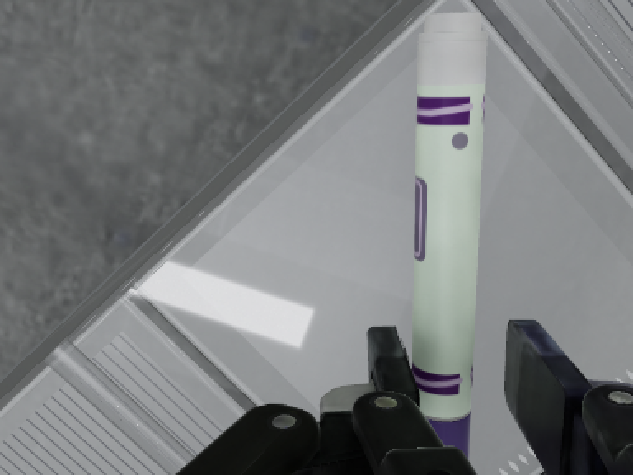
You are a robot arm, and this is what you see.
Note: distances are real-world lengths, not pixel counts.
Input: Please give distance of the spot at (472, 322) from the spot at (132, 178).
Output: 9.0 cm
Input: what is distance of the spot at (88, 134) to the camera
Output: 16.7 cm
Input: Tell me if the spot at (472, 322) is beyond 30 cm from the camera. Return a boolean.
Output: False
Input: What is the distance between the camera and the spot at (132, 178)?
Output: 17.0 cm
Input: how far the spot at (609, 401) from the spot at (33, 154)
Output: 13.6 cm
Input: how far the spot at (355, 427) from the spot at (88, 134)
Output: 9.8 cm
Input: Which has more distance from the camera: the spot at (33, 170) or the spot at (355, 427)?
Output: The spot at (33, 170)
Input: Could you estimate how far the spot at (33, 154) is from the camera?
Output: 16.3 cm
